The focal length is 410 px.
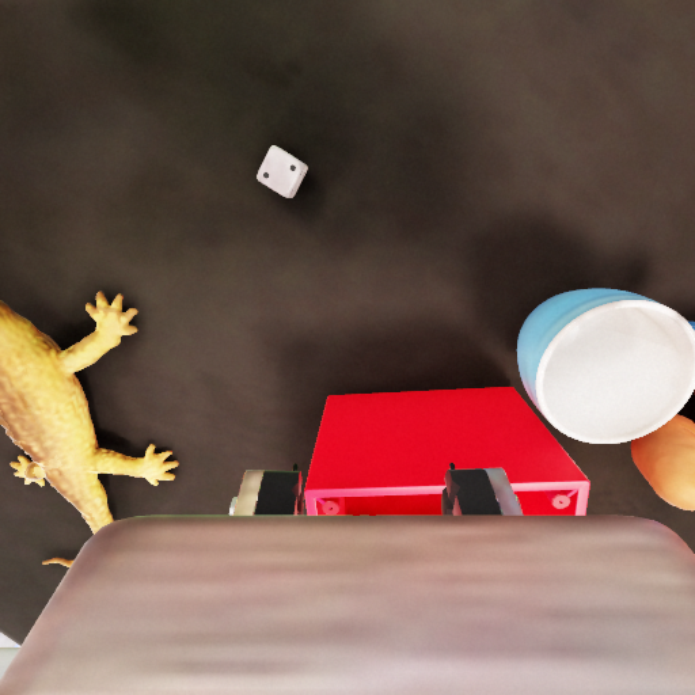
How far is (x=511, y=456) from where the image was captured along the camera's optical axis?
162mm

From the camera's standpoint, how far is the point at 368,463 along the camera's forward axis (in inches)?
6.49

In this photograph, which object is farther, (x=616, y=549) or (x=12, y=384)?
(x=12, y=384)

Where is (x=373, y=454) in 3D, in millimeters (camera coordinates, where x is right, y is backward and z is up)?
(11, -171, -44)

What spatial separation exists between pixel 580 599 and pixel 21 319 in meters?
0.236

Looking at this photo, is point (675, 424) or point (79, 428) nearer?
point (675, 424)

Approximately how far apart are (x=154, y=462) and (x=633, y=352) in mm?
254

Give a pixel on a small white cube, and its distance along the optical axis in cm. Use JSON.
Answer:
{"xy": [270, 173], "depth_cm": 17.5}

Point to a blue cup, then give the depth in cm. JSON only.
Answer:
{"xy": [634, 357], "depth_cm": 18.4}

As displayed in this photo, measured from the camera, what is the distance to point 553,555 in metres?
0.052

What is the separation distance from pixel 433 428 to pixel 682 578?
5.39 inches

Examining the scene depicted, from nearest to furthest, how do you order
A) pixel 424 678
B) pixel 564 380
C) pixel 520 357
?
1. pixel 424 678
2. pixel 520 357
3. pixel 564 380

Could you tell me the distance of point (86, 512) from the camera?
0.783 ft

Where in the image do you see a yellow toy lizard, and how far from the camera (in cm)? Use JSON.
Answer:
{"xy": [46, 382], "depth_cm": 20.0}

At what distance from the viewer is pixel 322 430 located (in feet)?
0.628

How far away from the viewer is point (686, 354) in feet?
0.516

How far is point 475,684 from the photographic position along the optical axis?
40 millimetres

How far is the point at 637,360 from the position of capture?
18.3 centimetres

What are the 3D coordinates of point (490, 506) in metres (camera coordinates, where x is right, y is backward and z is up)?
(0.034, -0.098, -0.038)
